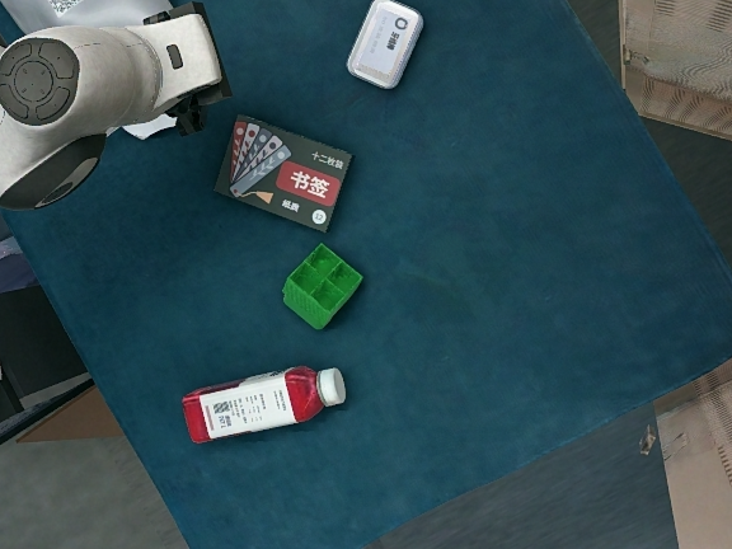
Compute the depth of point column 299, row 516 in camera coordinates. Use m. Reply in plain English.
Measured from the camera, point column 299, row 516 is 1.33 metres away.
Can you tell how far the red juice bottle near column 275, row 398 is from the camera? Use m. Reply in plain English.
In this image, the depth of the red juice bottle near column 275, row 398 is roughly 1.26 metres.
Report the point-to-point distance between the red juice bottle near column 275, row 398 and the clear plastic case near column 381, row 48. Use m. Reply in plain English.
Between the red juice bottle near column 275, row 398 and the clear plastic case near column 381, row 48, the distance is 0.41 metres.
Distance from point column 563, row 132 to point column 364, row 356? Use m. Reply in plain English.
The real-world distance between point column 364, row 356 and point column 563, row 132 is approximately 0.34 metres.
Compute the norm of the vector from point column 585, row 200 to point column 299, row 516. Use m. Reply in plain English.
The 3D distance between point column 585, row 200 and point column 299, row 516 comes to 0.50 metres.
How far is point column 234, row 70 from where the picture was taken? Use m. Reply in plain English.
Point column 234, row 70 lies at roughly 1.29 metres from the camera.
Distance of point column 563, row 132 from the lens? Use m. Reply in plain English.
Point column 563, row 132 appears at a camera distance of 1.22 metres.
